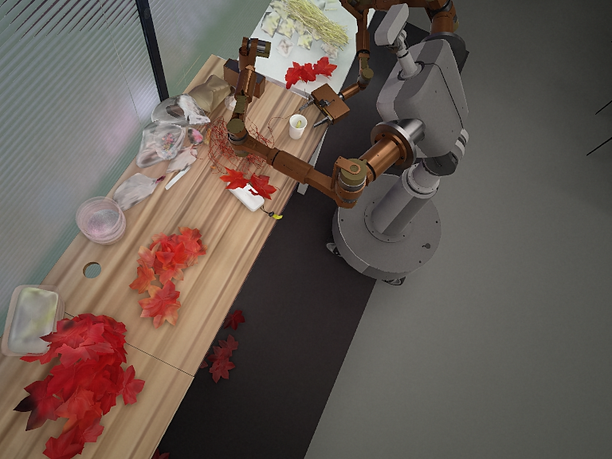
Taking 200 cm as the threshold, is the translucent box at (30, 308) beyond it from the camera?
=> No
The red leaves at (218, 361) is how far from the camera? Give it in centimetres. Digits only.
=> 212
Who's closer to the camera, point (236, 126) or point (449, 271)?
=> point (236, 126)
